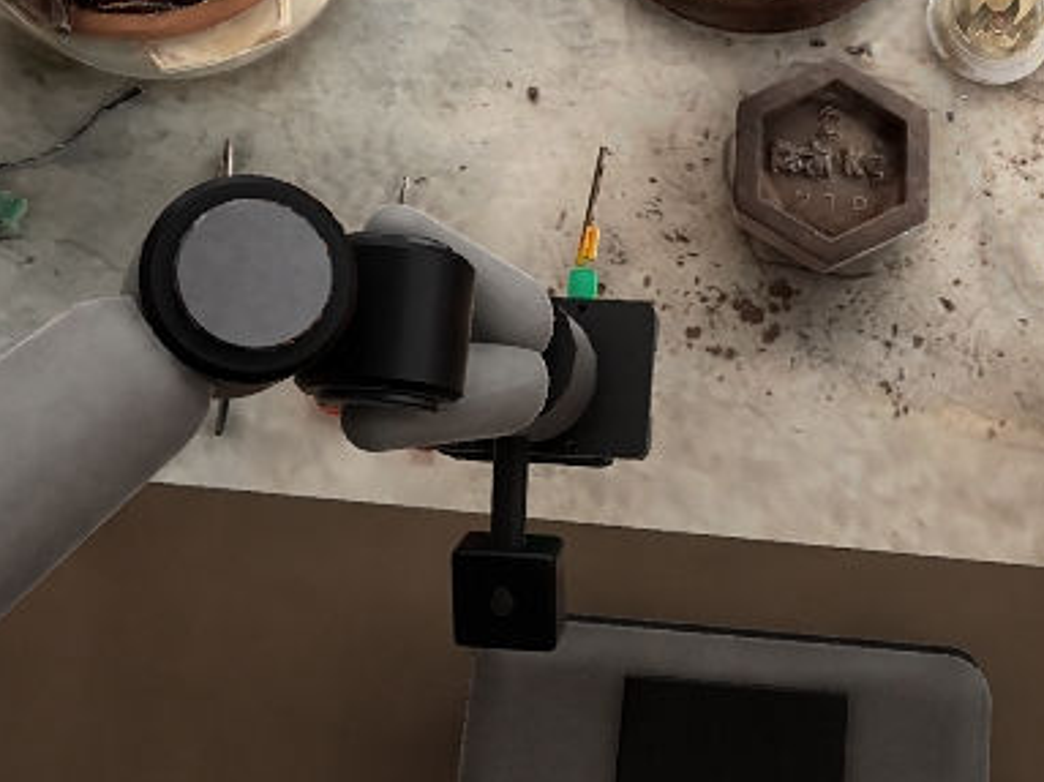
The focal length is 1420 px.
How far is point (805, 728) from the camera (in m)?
1.251
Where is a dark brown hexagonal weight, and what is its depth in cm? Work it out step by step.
Pixel: (808, 132)
Edges: (831, 57), (831, 269)
Size in the image = 269 - 57 = 212 px
True size: about 11.5 cm
Depth = focal length * true size / size in the image = 1420 * 11.5 / 212 = 77.0 cm
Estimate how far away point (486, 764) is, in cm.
123.4
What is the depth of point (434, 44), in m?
0.782
